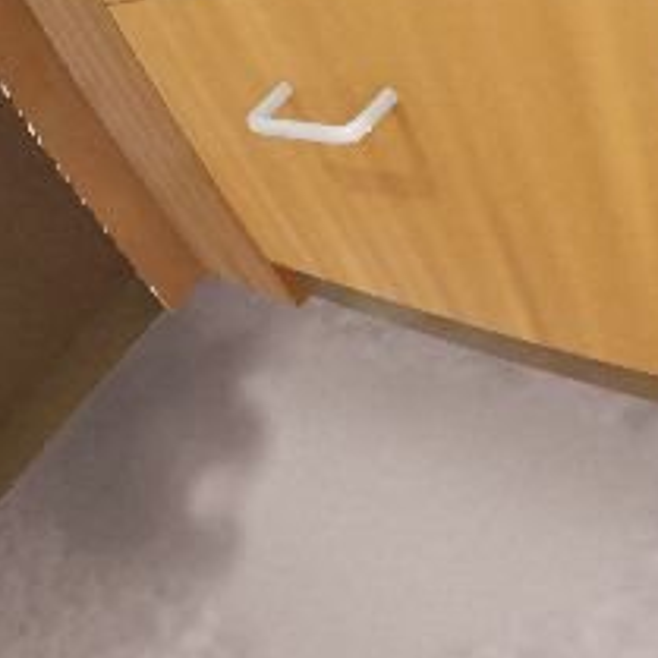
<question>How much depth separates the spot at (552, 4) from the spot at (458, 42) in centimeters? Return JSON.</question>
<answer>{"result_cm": 5.3}</answer>
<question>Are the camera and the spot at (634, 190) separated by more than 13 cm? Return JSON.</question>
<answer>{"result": true}</answer>
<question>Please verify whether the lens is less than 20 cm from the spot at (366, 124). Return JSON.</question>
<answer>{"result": false}</answer>
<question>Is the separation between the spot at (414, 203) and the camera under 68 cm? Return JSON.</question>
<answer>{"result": true}</answer>
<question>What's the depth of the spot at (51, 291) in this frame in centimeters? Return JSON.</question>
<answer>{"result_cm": 74.9}</answer>
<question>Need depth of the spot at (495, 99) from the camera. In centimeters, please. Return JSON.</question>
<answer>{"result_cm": 32.3}</answer>
